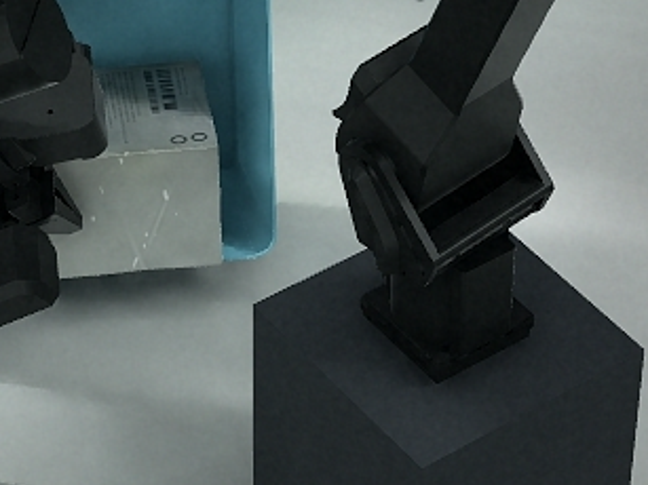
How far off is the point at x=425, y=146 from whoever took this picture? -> 1.59m
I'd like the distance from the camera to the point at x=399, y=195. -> 1.61m
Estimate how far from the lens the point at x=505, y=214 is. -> 1.64m
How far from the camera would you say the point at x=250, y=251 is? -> 1.96m
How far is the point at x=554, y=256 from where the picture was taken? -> 2.01m
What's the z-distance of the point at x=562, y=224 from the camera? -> 2.03m
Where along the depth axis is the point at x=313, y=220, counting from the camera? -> 2.03m
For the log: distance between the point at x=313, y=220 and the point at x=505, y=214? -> 0.40m
